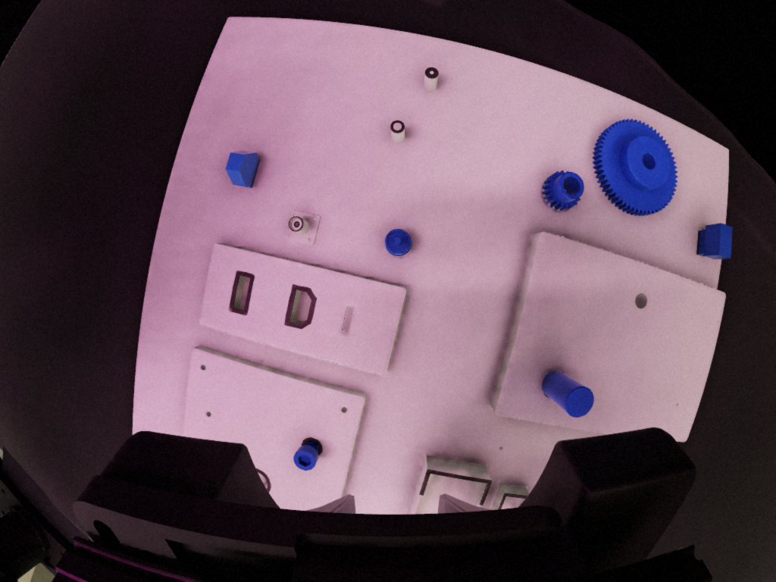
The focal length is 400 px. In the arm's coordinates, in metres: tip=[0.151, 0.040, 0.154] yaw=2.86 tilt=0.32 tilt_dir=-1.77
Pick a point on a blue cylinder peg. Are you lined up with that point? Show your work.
Blue cylinder peg: pixel (554, 383)
Where the gripper would land: (400, 429)
Gap right in the image ≈ 0.082 m
Gap up in the image ≈ 0.034 m
Image right, in the arm's axes = (cos(yaw), sin(yaw)) = (cos(2.86), sin(2.86)) = (-0.961, 0.278)
Image up, in the arm's axes = (-sin(yaw), cos(yaw)) = (-0.278, -0.961)
Move = gap right · image right + gap up · image up = 0.082 · (-0.961, 0.278) + 0.034 · (-0.278, -0.961) = (-0.088, -0.010) m
Goal = tip + move = (0.151, 0.040) + (-0.088, -0.010) = (0.063, 0.030) m
Distance to move = √((-0.088)² + (-0.010)²) = 0.089 m
Lined up (within 0.02 m)? 0.089 ≥ 0.02, so no
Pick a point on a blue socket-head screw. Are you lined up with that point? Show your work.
Blue socket-head screw: pixel (300, 458)
Where the gripper would land: (400, 429)
Gap right in the image ≈ -0.056 m
Gap up in the image ≈ -0.011 m
Image right, in the arm's axes = (cos(yaw), sin(yaw)) = (cos(2.86), sin(2.86)) = (-0.961, 0.278)
Image up, in the arm's axes = (-sin(yaw), cos(yaw)) = (-0.278, -0.961)
Move = gap right · image right + gap up · image up = -0.056 · (-0.961, 0.278) + (-0.011) · (-0.278, -0.961) = (0.057, -0.005) m
Goal = tip + move = (0.151, 0.040) + (0.057, -0.005) = (0.208, 0.035) m
Distance to move = √(0.057² + (-0.005)²) = 0.057 m
Lined up (within 0.02 m)? 0.057 ≥ 0.02, so no
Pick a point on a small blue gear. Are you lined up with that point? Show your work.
Small blue gear: pixel (574, 187)
Where the gripper would land: (400, 429)
Gap right in the image ≈ 0.101 m
Gap up in the image ≈ 0.141 m
Image right, in the arm's axes = (cos(yaw), sin(yaw)) = (cos(2.86), sin(2.86)) = (-0.961, 0.278)
Image up, in the arm's axes = (-sin(yaw), cos(yaw)) = (-0.278, -0.961)
Move = gap right · image right + gap up · image up = 0.101 · (-0.961, 0.278) + 0.141 · (-0.278, -0.961) = (-0.136, -0.107) m
Goal = tip + move = (0.151, 0.040) + (-0.136, -0.107) = (0.015, -0.067) m
Distance to move = √((-0.136)² + (-0.107)²) = 0.173 m
Lined up (within 0.02 m)? 0.173 ≥ 0.02, so no
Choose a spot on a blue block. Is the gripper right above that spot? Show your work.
Blue block: pixel (243, 175)
Where the gripper would land: (400, 429)
Gap right in the image ≈ -0.086 m
Gap up in the image ≈ 0.148 m
Image right, in the arm's axes = (cos(yaw), sin(yaw)) = (cos(2.86), sin(2.86)) = (-0.961, 0.278)
Image up, in the arm's axes = (-sin(yaw), cos(yaw)) = (-0.278, -0.961)
Move = gap right · image right + gap up · image up = -0.086 · (-0.961, 0.278) + 0.148 · (-0.278, -0.961) = (0.042, -0.166) m
Goal = tip + move = (0.151, 0.040) + (0.042, -0.166) = (0.193, -0.126) m
Distance to move = √(0.042² + (-0.166)²) = 0.171 m
Lined up (within 0.02 m)? 0.171 ≥ 0.02, so no
